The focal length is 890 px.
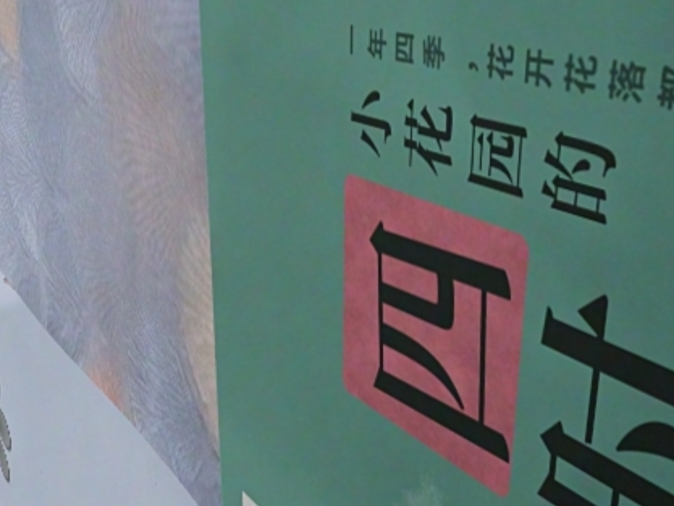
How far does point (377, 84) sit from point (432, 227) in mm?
19

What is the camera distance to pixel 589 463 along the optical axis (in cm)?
9.6

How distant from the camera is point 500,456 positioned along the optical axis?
4.23 inches

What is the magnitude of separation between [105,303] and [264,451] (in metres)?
0.10

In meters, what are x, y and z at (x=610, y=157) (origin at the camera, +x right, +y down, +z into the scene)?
(0.026, -0.009, 0.086)

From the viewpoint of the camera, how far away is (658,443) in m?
0.09

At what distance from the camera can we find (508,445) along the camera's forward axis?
0.347 feet

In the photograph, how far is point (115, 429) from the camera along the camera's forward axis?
262 millimetres

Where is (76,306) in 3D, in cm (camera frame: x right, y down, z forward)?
(-7.8, 1.6, 26.3)

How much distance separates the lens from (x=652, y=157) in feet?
0.27

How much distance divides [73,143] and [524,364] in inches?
6.66

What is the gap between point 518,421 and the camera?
0.10 metres

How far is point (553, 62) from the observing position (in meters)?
0.09

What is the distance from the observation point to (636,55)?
0.08 metres

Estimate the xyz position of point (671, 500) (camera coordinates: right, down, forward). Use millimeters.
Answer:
(32, 24, 88)
